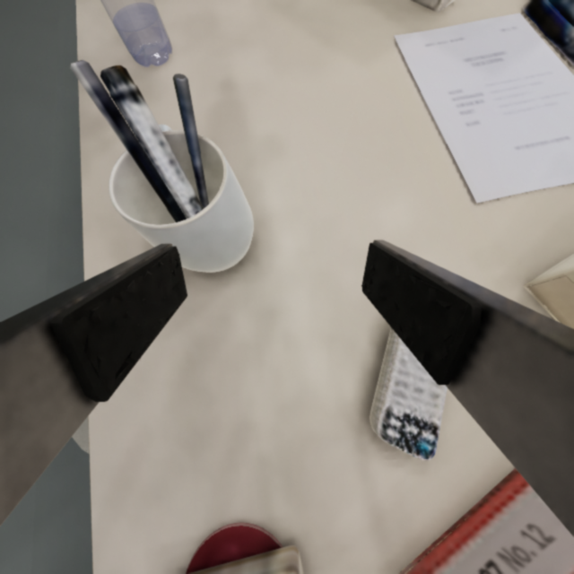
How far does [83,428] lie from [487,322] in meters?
0.958

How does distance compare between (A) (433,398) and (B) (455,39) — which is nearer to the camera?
(A) (433,398)

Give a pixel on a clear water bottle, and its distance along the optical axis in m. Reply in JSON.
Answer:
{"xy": [150, 27], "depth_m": 0.293}

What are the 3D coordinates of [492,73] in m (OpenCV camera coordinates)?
(0.286, -0.296, 0.304)

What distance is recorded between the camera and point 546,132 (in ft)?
0.903

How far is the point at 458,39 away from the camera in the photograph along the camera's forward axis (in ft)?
1.061

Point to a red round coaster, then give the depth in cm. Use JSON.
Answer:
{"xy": [240, 534], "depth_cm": 17.8}

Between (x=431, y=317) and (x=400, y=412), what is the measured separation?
0.547ft

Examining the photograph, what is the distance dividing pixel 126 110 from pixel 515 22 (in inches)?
22.16

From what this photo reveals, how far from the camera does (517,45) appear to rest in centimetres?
31.7

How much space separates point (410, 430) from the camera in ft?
0.572

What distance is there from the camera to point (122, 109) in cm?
13.7

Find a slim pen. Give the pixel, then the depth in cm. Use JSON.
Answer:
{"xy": [86, 74], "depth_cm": 12.1}

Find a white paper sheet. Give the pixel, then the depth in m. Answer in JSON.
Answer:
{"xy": [498, 140], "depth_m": 0.274}

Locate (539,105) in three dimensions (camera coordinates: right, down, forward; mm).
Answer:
(331, -238, 287)

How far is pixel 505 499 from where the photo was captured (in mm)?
173

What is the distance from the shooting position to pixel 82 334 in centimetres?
4.3

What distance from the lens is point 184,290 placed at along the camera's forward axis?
9.0 centimetres

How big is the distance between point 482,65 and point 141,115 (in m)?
0.453

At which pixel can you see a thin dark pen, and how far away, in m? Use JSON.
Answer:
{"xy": [180, 87], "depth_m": 0.130}

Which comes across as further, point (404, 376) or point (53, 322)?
point (404, 376)

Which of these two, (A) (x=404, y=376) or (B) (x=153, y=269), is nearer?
(B) (x=153, y=269)
